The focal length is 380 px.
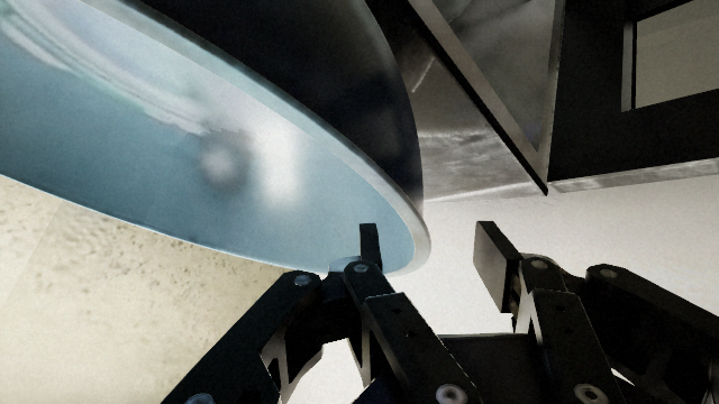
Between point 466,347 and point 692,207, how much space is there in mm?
325

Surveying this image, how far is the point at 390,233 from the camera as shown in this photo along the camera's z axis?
0.23 m

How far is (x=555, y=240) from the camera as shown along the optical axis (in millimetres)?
368

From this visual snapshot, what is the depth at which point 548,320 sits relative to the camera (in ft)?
0.30

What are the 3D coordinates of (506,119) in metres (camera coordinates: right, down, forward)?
(0.115, -0.064, 0.300)

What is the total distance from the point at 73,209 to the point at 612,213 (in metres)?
0.51

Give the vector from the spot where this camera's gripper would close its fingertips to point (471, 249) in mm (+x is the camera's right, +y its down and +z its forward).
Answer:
(94, 35, 252)

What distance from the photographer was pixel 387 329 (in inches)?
3.46

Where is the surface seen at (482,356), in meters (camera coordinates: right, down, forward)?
(0.029, 0.036, 0.090)

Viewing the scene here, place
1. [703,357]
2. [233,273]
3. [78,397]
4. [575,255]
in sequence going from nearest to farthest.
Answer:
[703,357] < [575,255] < [78,397] < [233,273]

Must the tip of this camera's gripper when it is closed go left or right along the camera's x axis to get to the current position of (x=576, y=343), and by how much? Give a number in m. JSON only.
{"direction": "right", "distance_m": 0.018}

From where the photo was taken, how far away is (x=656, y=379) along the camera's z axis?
0.340ft

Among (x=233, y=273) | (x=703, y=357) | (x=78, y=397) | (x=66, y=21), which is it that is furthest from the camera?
(x=233, y=273)

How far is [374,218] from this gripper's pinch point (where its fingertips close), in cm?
8.7

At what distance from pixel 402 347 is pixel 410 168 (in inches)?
2.62

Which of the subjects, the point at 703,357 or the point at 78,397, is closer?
the point at 703,357

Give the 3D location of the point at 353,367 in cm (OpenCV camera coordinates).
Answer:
(-0.7, 19.8, 45.9)

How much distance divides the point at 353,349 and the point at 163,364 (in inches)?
15.94

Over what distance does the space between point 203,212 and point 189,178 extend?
0.101 feet

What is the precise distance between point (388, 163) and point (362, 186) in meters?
0.16

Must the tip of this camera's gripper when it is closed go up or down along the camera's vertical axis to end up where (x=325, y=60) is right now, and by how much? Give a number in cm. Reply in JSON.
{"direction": "up", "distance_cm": 5.3}

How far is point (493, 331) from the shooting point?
0.37 metres

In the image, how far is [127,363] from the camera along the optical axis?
16.05 inches

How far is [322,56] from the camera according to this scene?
0.10 metres

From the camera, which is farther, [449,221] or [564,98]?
[449,221]

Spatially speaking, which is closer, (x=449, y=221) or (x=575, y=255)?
(x=575, y=255)

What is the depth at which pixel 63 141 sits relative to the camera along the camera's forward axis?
0.28 metres
